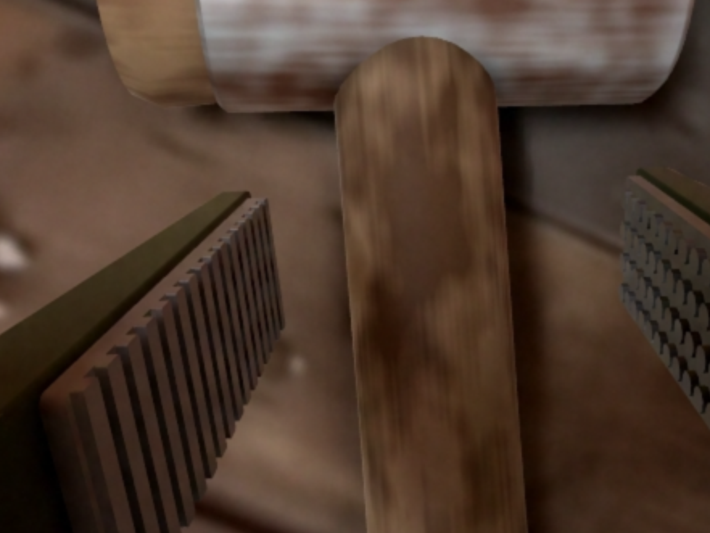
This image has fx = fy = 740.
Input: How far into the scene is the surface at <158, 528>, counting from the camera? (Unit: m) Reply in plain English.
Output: The surface at <158, 528> appears at a camera distance of 0.07 m.
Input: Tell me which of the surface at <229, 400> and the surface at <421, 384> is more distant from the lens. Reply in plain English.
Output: When the surface at <229, 400> and the surface at <421, 384> are compared by camera distance, the farther is the surface at <421, 384>.
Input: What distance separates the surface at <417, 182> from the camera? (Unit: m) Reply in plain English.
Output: From the lens, the surface at <417, 182> is about 0.13 m away.
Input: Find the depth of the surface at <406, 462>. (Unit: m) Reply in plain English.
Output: Seen from the camera, the surface at <406, 462> lies at a depth of 0.13 m.
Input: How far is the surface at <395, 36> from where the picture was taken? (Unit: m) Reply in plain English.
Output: The distance between the camera and the surface at <395, 36> comes out to 0.13 m.
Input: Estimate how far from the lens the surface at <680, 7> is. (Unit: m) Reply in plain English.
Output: The distance between the lens and the surface at <680, 7> is 0.13 m.
